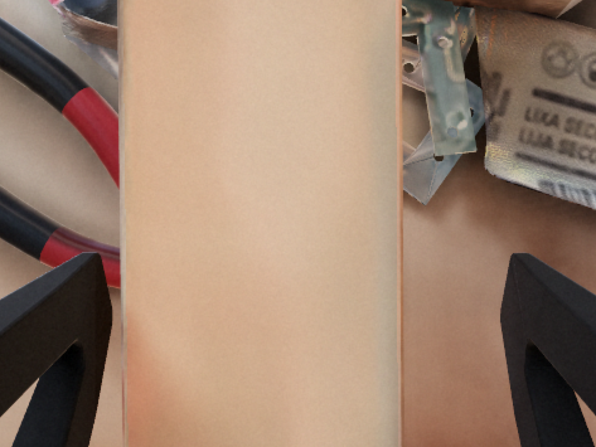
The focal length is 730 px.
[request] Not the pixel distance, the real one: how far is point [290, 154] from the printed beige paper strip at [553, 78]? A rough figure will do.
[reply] About 6 inches
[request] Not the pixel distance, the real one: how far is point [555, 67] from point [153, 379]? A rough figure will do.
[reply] About 7 inches
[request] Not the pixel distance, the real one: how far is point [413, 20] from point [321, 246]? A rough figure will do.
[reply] About 5 inches
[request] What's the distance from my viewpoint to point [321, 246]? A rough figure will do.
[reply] About 4 inches
